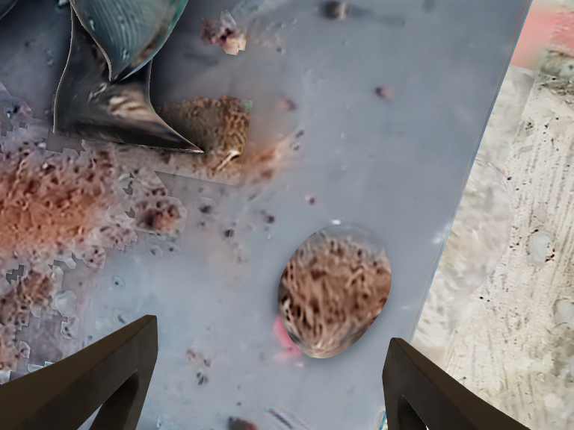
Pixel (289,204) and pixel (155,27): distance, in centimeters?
approx. 10.4 centimetres

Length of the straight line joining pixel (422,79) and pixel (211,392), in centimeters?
approx. 20.3 centimetres

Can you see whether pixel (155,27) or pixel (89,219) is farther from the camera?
pixel (89,219)

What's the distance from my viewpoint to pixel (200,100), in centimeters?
approx. 21.1 centimetres

